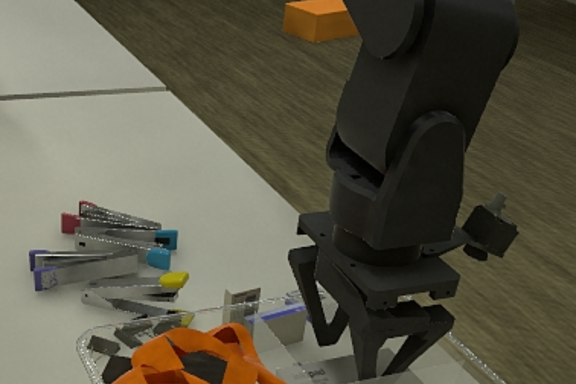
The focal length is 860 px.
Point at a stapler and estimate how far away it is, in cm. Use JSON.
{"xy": [70, 223], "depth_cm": 79.6}
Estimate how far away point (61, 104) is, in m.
1.099
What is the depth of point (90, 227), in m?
0.777
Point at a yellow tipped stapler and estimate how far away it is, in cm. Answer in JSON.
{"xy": [99, 290], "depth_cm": 69.4}
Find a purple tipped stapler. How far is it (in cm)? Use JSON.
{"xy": [48, 276], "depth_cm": 71.1}
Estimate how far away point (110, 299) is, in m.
0.700
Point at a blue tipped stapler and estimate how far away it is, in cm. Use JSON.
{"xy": [151, 249], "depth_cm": 75.7}
